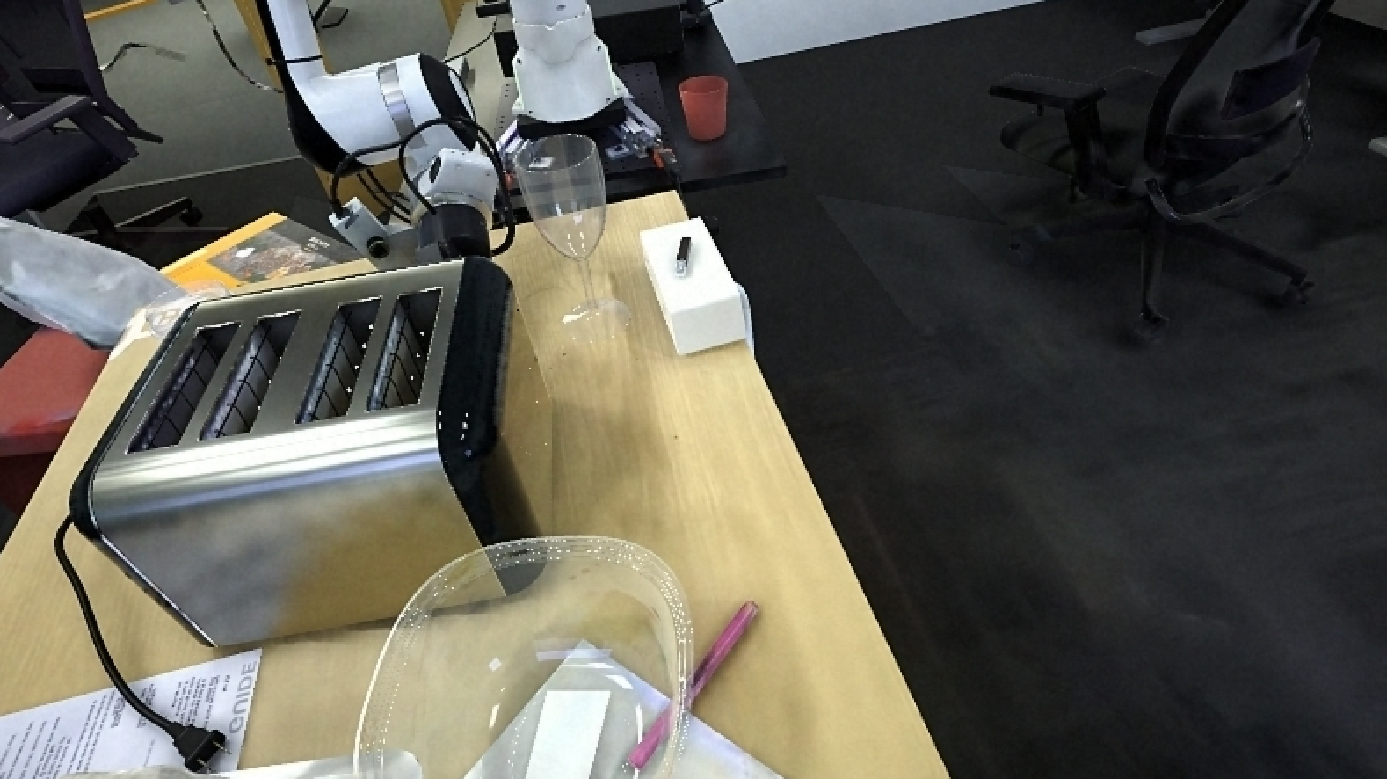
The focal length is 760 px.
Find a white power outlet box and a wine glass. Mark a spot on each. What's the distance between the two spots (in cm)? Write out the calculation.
White power outlet box: at (707, 287), depth ≈ 79.0 cm
Wine glass: at (554, 189), depth ≈ 71.0 cm
Gap in the image plane ≈ 16.6 cm
Depth gap = 79.0 - 71.0 = 8.0 cm
Straight-line distance = √(gap in the image plane² + depth gap²) = √(16.6² + 8.0²) = 18.4 cm
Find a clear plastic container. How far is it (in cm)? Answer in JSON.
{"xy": [487, 665], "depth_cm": 53.7}
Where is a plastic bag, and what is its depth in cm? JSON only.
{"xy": [87, 276], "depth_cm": 107.0}
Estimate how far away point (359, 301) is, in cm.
61.1
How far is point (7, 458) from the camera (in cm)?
118.4
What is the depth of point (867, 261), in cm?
217.1
